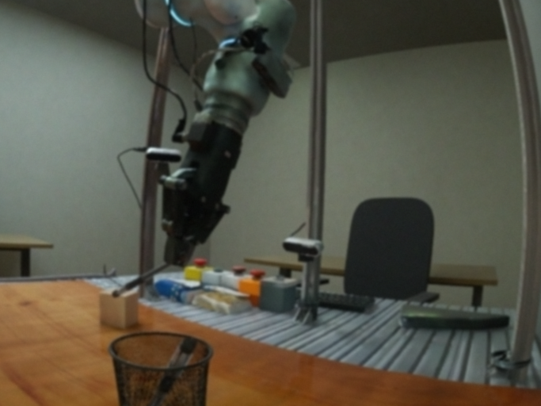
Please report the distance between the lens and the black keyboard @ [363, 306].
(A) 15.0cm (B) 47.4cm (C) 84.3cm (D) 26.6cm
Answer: C
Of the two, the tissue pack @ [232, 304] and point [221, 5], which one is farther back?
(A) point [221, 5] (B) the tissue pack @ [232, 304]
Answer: B
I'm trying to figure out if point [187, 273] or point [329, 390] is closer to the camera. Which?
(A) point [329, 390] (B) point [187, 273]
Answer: A
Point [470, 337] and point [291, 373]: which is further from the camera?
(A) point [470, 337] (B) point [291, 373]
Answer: A
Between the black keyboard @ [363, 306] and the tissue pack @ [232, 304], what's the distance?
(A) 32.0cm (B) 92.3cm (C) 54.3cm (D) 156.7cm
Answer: A
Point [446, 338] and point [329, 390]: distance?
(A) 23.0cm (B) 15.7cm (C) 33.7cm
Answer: C
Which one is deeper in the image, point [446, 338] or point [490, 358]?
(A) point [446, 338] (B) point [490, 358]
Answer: A
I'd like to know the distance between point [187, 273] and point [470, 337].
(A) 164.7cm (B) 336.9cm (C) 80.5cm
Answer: C
